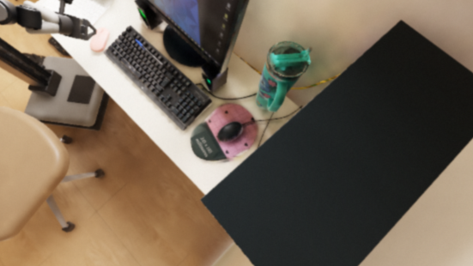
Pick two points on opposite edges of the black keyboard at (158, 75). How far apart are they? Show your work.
Physical size ≈ 14.7 cm
Endpoints: (143, 91), (171, 63)
Apparent size = √((171 - 143)² + (91 - 63)²) = 40 px
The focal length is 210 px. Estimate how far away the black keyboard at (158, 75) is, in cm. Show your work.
Depth = focal length × physical size / apparent size = 210 × 14.7 / 40 = 77.2 cm
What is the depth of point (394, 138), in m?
0.314
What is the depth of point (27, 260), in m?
1.377
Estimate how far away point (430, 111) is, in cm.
32.3
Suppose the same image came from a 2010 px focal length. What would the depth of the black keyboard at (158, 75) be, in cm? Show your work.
Depth = focal length × physical size / apparent size = 2010 × 14.7 / 40 = 738.7 cm
